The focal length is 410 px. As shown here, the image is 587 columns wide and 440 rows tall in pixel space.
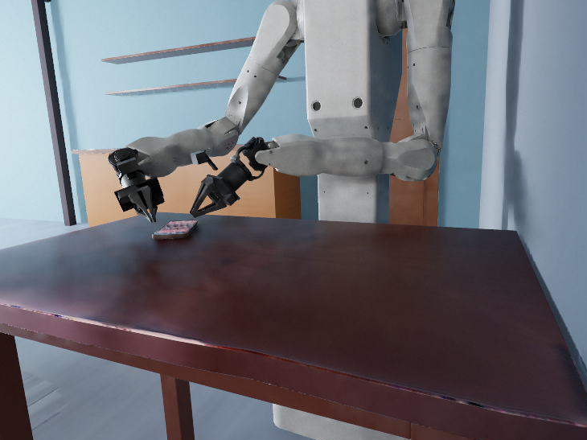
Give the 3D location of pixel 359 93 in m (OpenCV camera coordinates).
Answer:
(0.175, -0.333, 1.086)

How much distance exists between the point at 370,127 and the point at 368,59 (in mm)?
171

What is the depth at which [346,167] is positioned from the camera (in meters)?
1.04

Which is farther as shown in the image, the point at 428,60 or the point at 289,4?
the point at 289,4

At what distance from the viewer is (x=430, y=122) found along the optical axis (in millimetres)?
1089

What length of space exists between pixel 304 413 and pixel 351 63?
1060 mm

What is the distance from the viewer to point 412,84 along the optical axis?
1096 mm

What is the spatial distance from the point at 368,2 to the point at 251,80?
17.42 inches

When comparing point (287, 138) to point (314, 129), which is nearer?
point (287, 138)

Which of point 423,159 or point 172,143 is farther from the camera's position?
point 172,143

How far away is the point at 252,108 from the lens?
1378 millimetres

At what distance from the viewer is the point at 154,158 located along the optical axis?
1.09m

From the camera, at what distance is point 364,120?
3.618ft

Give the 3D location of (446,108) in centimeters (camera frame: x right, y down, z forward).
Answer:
(40.7, -29.7, 109.4)

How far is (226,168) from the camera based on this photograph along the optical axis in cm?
97.6

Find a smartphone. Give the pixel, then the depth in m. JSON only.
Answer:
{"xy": [171, 233], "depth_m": 0.918}

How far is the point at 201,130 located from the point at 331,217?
49.0cm

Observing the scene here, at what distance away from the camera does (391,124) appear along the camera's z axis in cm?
129.0
